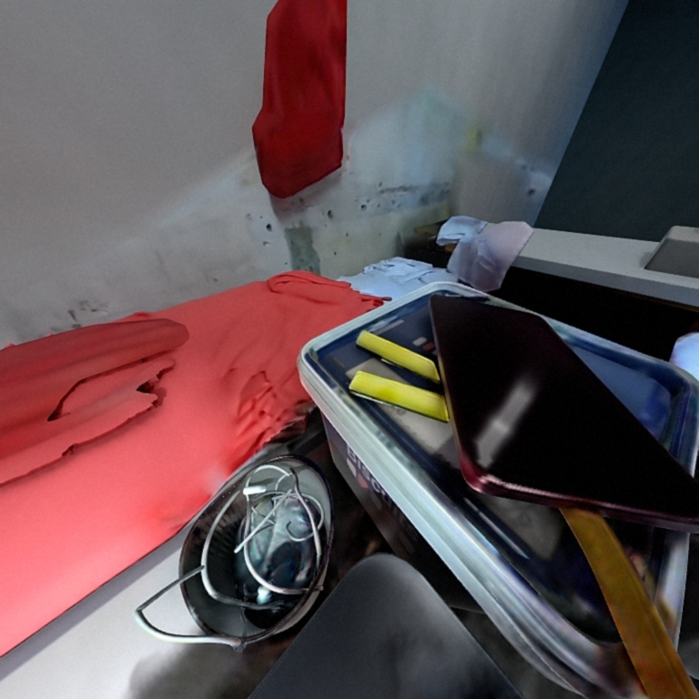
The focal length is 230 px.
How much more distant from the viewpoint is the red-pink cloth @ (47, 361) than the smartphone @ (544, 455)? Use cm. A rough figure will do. Approx. 19 centimeters.
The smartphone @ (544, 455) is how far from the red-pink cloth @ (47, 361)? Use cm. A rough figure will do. Approx. 48 centimeters.
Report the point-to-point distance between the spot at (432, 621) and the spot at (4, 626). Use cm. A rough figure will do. Approx. 26 centimeters.
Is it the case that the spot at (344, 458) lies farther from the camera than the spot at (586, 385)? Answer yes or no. Yes.
